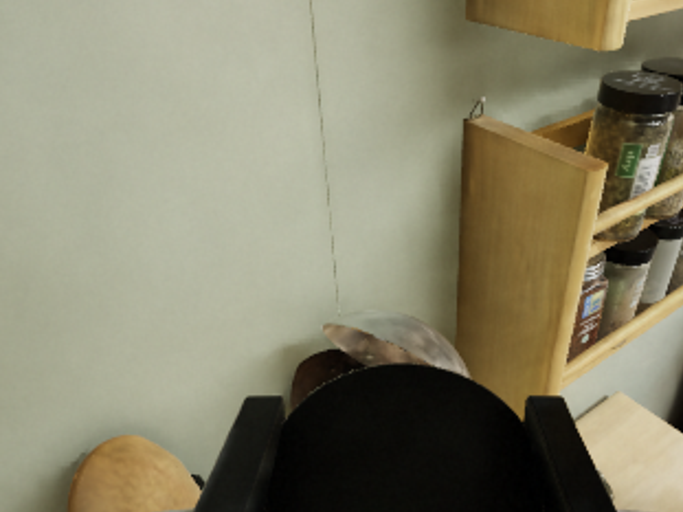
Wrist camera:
Give me the range from the camera to the wooden spice shelf at (510,293). Give it in centimetres. No need to be exact.

36 centimeters

How much further from the lens than point (323,444) is point (365,225) in centimetres? No need to be exact.

24 centimeters

Is point (159,113) nearer the camera than point (194,313), or is it the reverse?

point (159,113)

So how far away from us is point (381,38) in this picture in centimetres? No need to be exact.

29 centimeters

